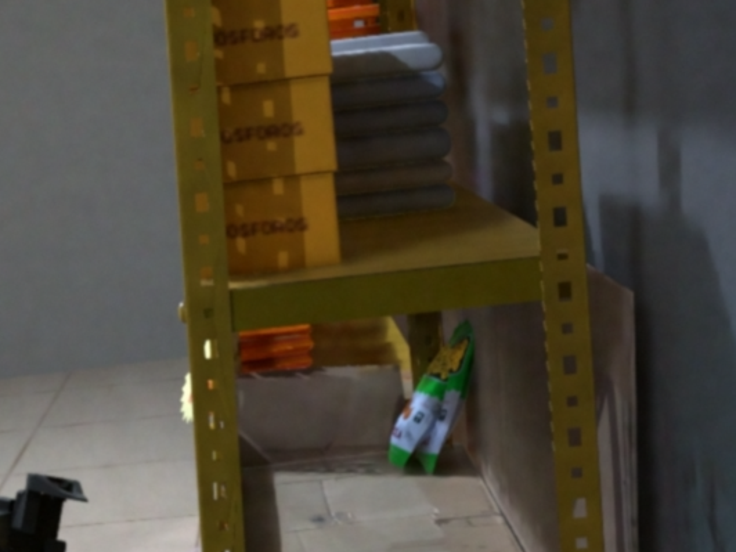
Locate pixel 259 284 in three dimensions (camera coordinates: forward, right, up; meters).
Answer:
(1.105, -0.074, -0.006)

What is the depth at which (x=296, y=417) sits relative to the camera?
2.046 m

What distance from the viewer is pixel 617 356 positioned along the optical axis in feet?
3.845

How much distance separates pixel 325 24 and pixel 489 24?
0.709 metres

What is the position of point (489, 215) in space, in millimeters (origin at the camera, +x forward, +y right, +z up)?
(1375, 99, 50)

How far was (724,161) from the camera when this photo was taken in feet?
3.059

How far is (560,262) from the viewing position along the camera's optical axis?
3.615 feet

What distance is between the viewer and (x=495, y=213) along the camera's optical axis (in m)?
1.380

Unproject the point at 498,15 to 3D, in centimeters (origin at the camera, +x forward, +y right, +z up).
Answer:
(174.0, 13.3, 26.9)

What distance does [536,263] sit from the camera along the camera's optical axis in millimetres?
1114

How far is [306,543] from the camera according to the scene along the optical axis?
67.19 inches

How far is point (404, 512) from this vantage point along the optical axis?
1.790m

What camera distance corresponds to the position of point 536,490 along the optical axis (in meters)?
1.550
